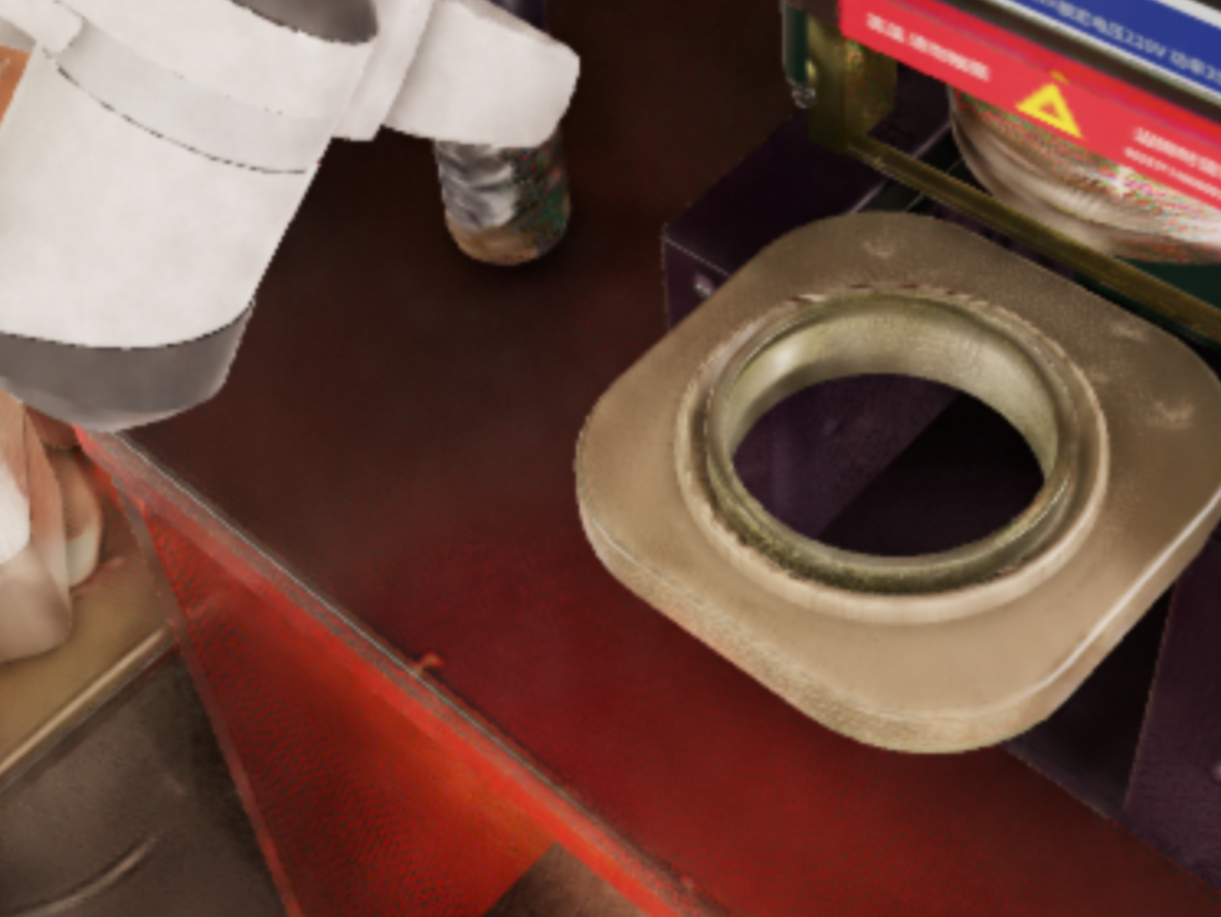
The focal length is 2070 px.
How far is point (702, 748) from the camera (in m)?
0.74
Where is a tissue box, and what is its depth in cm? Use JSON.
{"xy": [24, 617], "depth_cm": 118.3}
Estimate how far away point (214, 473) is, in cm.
86.7
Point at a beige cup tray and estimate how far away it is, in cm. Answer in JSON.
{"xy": [911, 682], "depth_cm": 53.6}
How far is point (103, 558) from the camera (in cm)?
125.1
